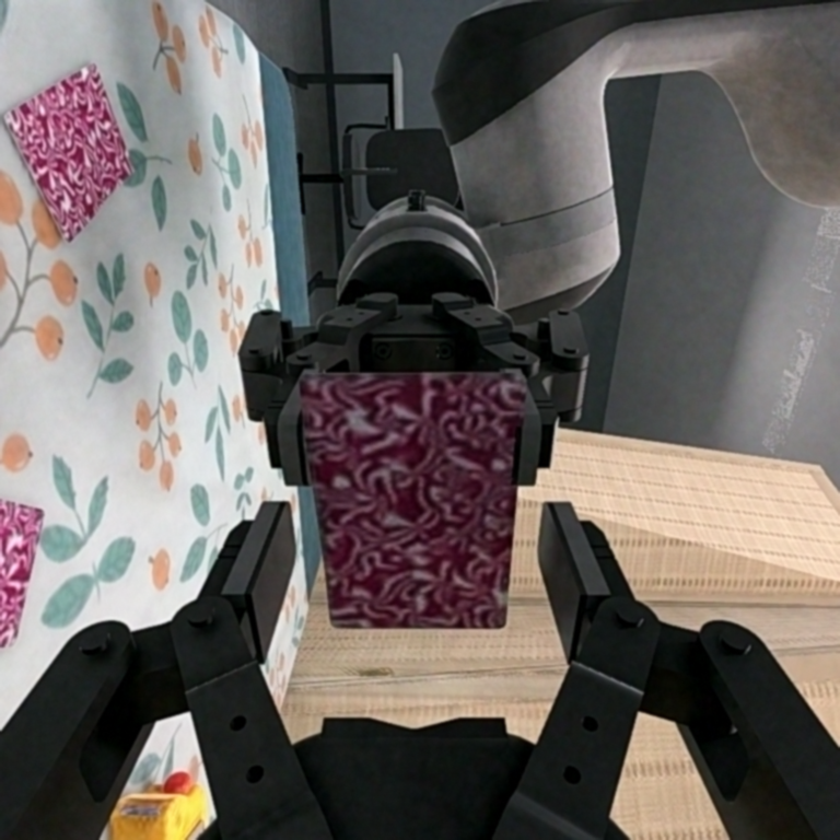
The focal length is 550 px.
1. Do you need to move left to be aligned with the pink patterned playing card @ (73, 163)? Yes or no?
Yes
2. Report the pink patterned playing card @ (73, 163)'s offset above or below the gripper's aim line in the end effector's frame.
Up by 0.087 m
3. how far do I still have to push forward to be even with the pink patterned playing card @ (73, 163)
0.173 m
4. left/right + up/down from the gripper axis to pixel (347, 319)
Left by 0.026 m, up by 0.038 m
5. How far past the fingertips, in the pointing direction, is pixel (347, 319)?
0.074 m
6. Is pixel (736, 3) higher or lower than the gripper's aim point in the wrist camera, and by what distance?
Up by 0.167 m
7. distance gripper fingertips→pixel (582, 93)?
0.277 m
